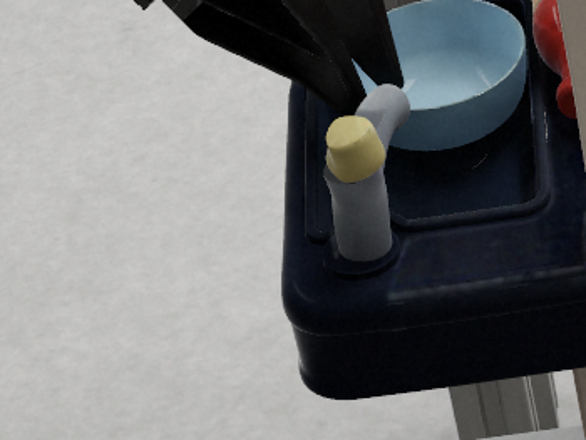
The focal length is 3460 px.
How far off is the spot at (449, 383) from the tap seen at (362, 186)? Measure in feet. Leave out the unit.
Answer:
0.3
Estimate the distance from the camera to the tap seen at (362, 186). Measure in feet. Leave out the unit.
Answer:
3.9
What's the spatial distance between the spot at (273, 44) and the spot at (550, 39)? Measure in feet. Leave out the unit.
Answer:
0.3
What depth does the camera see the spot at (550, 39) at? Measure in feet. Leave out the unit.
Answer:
4.2
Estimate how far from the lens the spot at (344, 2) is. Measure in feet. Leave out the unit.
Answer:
4.2
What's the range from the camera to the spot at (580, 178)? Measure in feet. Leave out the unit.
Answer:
4.1
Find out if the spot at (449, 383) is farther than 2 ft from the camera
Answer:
Yep.
